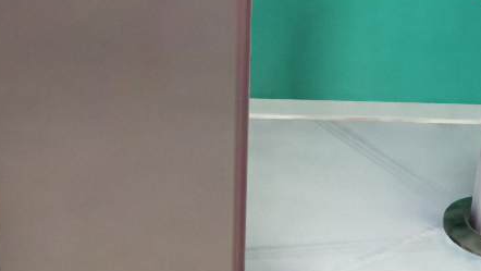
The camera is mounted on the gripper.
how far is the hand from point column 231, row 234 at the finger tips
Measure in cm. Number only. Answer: 8.0
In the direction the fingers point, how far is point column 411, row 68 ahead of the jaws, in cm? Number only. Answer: 17.2
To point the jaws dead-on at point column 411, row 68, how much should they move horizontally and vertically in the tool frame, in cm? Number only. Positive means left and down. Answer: (-6.5, 6.1)
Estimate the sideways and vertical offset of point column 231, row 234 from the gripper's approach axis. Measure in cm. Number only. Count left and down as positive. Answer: (0.3, 5.4)
